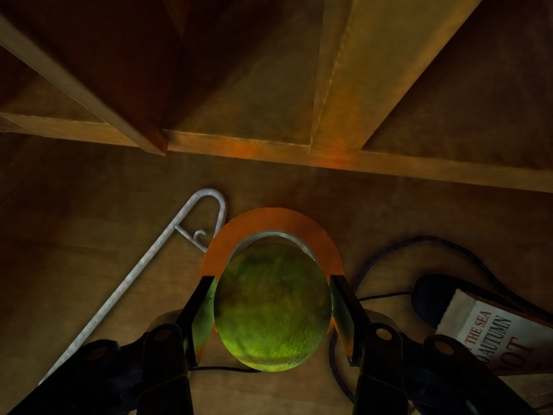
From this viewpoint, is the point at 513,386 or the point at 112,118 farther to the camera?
the point at 513,386

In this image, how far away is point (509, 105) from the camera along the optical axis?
83 mm

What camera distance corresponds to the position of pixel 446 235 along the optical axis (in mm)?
232

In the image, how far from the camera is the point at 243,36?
90 millimetres

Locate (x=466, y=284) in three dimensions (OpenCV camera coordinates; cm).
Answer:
(17.6, 7.1, 20.3)

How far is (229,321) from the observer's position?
0.311ft

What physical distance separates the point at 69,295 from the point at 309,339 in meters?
0.262

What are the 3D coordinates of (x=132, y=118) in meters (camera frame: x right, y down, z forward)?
(-0.044, -0.027, 0.067)

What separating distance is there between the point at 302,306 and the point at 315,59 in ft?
0.332

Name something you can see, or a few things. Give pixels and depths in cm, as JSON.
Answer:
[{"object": "white clothes hanger", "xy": [77, 345], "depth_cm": 20.8}, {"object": "tennis ball", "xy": [284, 322], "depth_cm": 8.9}]

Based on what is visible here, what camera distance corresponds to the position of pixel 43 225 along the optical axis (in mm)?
238

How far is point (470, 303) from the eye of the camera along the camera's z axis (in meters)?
0.167

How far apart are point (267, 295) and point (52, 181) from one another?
301 millimetres

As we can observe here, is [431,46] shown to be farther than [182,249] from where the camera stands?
No

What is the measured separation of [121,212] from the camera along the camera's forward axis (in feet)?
0.788

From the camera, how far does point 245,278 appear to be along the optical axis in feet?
0.322

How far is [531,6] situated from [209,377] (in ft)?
1.044

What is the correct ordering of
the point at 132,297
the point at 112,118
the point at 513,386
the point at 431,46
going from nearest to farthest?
the point at 431,46 → the point at 112,118 → the point at 513,386 → the point at 132,297
